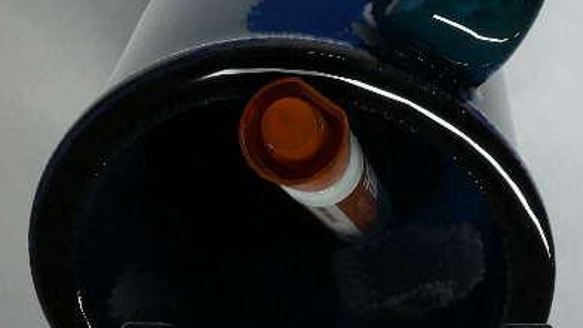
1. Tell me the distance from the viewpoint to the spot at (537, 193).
about 20.6 centimeters
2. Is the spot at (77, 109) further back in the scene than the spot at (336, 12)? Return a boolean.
true
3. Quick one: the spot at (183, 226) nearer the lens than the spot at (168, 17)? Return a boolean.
false
